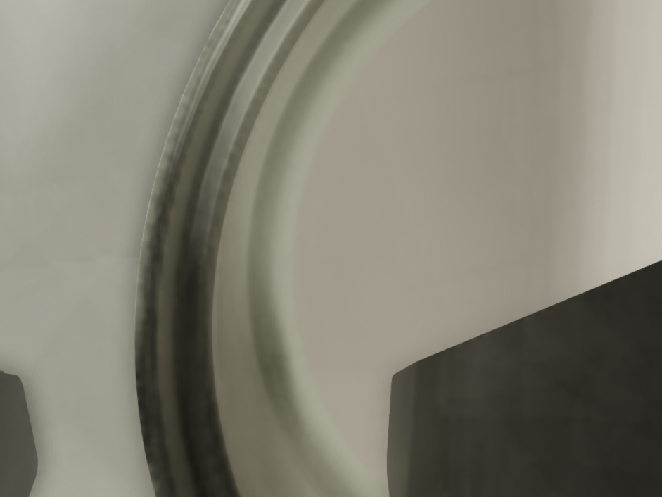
<question>Give the 3D distance separating pixel (449,155) and pixel (282,334). Give it in centimetres.</question>
<answer>2.8 cm.</answer>
<question>Give the 3D distance separating pixel (312,167) and pixel (634,24). Give it in centimetres.</question>
<answer>3.9 cm.</answer>
<question>Give the 3D distance separating pixel (67,201) and pixel (387,398). Give it in centimetres.</question>
<answer>4.4 cm.</answer>
<question>how far away is pixel (387,398) from the camera in this shot
Give it in centimetres.</question>
<answer>10.6 cm.</answer>
<question>Report the depth value at pixel (86,129). Give it in centimetres.</question>
<answer>10.1 cm.</answer>
<question>What depth would a depth sensor at the camera report for pixel (282,334) in centimetres?</question>
<answer>10.4 cm.</answer>
<question>Depth reading at pixel (634,24) in centimetres?</question>
<answer>10.0 cm.</answer>
<question>Estimate the camera's range to pixel (449,155). Give it in centimetres.</question>
<answer>10.2 cm.</answer>
